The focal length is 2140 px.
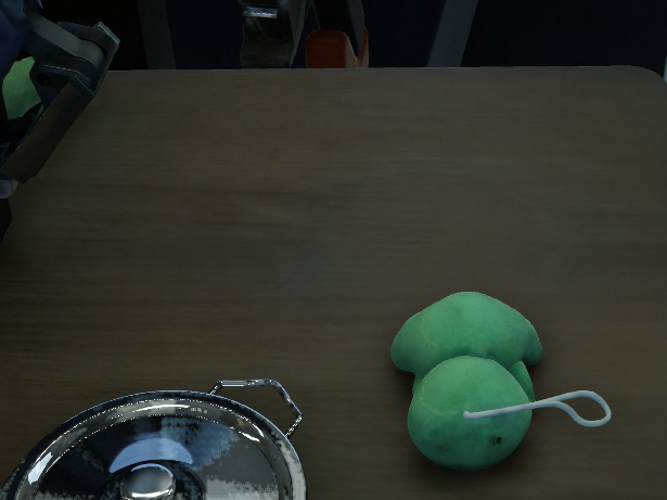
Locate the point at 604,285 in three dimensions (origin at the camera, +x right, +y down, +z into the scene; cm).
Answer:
(9.9, 1.3, 78.3)

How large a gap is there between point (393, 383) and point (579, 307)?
0.250ft

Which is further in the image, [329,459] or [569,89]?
[569,89]

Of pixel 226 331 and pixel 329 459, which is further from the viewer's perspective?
pixel 226 331

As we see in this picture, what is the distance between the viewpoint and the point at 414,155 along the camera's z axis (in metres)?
0.847

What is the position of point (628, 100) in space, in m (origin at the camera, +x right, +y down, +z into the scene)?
(0.119, -0.060, 0.863)

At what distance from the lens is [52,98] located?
29.22 inches

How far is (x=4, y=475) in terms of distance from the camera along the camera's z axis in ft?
2.413

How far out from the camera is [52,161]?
2.829 feet

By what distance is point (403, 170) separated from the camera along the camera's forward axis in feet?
2.758

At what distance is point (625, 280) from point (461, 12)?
92.7 cm

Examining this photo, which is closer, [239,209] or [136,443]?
[136,443]

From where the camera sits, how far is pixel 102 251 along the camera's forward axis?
2.687 feet

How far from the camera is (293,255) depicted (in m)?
0.809

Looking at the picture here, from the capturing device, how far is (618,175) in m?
0.829

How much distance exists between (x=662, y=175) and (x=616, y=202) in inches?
0.94

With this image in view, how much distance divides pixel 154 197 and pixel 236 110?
0.200 ft

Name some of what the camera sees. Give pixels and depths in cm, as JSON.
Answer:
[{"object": "silver pot", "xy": [294, 425], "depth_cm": 70.7}, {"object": "green plush toy", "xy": [489, 349], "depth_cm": 72.3}]
